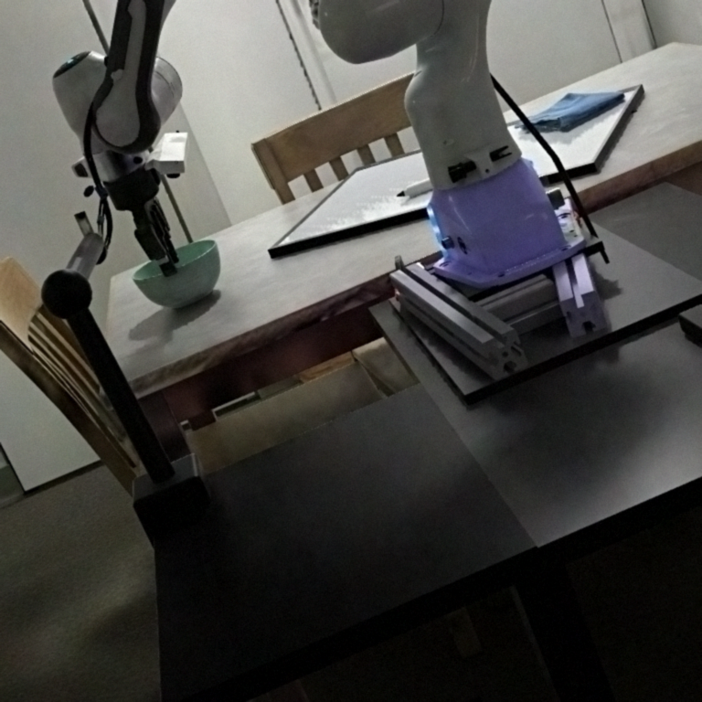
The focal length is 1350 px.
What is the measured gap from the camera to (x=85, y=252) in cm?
164.3

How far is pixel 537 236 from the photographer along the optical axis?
5.223 ft

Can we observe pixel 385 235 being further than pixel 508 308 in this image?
Yes

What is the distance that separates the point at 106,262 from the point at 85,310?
2419 millimetres

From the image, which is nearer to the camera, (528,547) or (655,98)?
(528,547)

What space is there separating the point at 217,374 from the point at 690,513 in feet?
3.375

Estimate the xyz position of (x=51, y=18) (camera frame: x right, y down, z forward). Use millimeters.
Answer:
(-812, -901, 3659)

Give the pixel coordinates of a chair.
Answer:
(355,123)

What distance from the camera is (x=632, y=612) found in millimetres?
2300

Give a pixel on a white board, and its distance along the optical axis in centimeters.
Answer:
[377, 185], 243.0 centimeters

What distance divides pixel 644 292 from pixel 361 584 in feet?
1.800

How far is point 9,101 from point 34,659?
1.555 m

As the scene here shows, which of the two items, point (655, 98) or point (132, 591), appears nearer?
point (655, 98)

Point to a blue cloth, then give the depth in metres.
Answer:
(564, 108), 2.342 metres

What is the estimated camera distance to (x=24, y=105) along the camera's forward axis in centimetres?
370.7

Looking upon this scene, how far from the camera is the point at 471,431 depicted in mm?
1388

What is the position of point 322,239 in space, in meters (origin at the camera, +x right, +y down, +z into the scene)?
(-0.048, -0.183, 2.228)

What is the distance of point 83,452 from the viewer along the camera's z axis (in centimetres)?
399.5

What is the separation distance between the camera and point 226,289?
2207mm

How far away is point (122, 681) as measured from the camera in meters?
2.753
